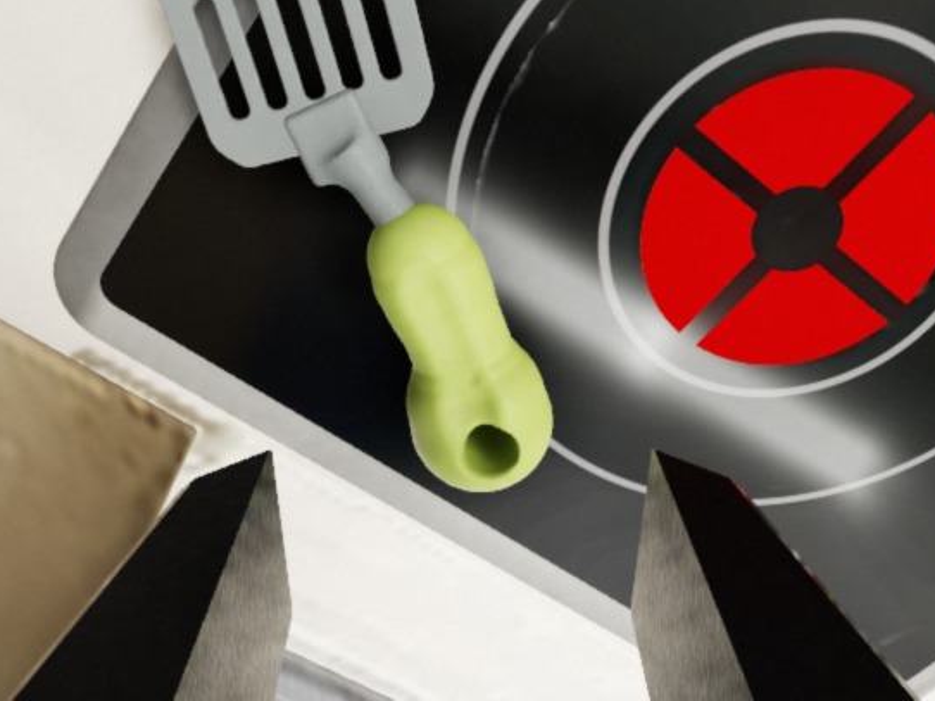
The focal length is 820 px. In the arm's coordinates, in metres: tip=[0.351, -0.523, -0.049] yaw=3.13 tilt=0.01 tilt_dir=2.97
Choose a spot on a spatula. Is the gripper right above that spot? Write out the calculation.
Spatula: pixel (418, 271)
Where the gripper would land: (459, 399)
Gap right in the picture ≈ -0.006 m
Gap up in the picture ≈ 0.020 m
Picture right, in the arm's axes = (cos(yaw), sin(yaw)) = (cos(3.13), sin(3.13)) = (-1.000, 0.012)
Picture up, in the arm's axes = (-sin(yaw), cos(yaw)) = (-0.012, -1.000)
Move = gap right × picture right + gap up × picture up = -0.006 × (-1.000, 0.012) + 0.020 × (-0.012, -1.000) = (0.006, -0.020) m
Goal = tip + move = (0.351, -0.523) + (0.006, -0.020) = (0.357, -0.543) m
Length of the move = √(0.006² + (-0.020)²) = 0.021 m
Lined up (within 0.02 m)? 0.021 ≥ 0.02, so no
